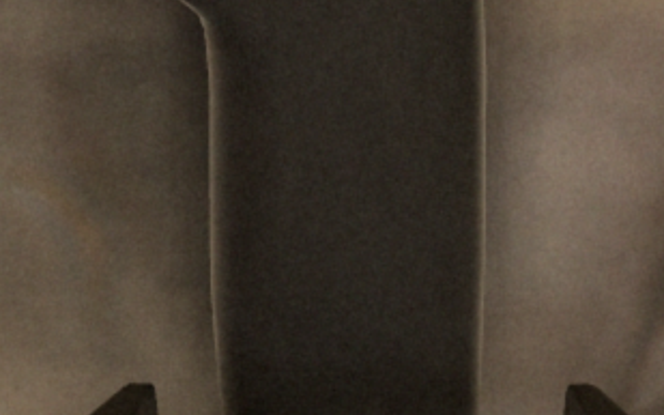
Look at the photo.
Give me the range from the camera to the black handled knife located at (x=364, y=289). Estimated at 100 mm.
Tell me the distance from the camera to the spot at pixel (x=355, y=373). It's 105 mm away.
What's the camera depth reading for the spot at pixel (x=248, y=78)? The camera is 89 mm from the spot at pixel (x=248, y=78).
What's the camera depth reading for the spot at pixel (x=506, y=26)? Close to 114 mm.
For this photo, is the spot at pixel (x=220, y=80) or the spot at pixel (x=497, y=106) closer to the camera? The spot at pixel (x=220, y=80), it seems.
